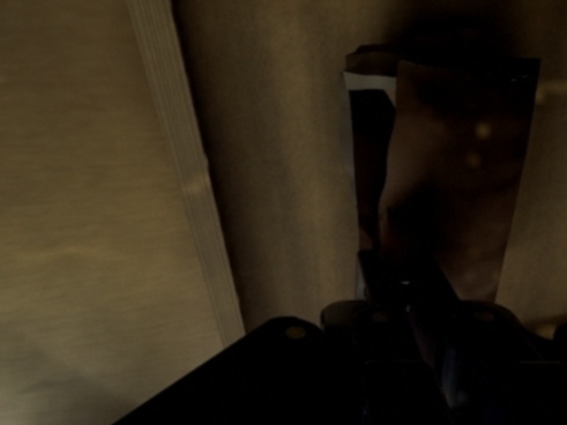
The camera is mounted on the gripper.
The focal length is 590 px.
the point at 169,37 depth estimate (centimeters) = 11.9
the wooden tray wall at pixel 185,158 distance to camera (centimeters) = 13.9
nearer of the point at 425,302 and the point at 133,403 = point at 425,302
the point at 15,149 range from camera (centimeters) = 15.6
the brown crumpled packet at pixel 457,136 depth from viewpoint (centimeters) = 14.0
